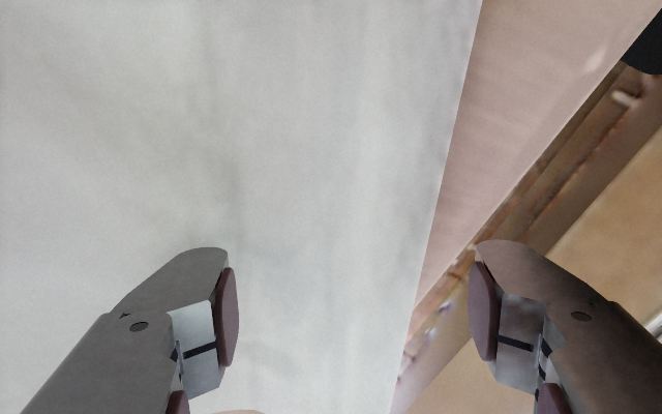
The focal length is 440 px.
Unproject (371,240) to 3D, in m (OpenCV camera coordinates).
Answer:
(0.015, 0.013, 0.163)

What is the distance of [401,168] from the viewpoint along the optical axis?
0.146 meters

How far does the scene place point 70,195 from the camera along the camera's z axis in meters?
0.168

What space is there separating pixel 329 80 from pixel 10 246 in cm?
14.7

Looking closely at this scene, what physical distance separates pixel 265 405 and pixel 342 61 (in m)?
0.226

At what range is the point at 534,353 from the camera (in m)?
0.135

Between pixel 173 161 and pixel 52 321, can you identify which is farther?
pixel 52 321

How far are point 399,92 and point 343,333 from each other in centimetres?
11.4

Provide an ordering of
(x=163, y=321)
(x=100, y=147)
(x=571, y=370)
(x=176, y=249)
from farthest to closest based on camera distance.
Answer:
(x=176, y=249) > (x=100, y=147) > (x=163, y=321) > (x=571, y=370)

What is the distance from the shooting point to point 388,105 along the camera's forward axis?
0.131 metres

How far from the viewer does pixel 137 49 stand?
0.142m

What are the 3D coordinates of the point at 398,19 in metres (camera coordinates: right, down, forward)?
(0.018, -0.050, 0.117)

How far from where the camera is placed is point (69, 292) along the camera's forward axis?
0.644 ft

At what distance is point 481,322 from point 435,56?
90 millimetres

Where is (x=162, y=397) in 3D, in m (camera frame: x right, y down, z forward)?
(-0.036, 0.041, 0.094)

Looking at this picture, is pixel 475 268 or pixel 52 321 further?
pixel 52 321

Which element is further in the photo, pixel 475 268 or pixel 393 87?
pixel 475 268

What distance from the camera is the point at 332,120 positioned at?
0.448 feet

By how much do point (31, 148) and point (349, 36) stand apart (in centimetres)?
11.9

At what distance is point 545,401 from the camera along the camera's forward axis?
9.9cm

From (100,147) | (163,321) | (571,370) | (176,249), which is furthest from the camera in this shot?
(176,249)

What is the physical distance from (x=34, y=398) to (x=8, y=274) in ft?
0.380

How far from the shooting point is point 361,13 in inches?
4.58
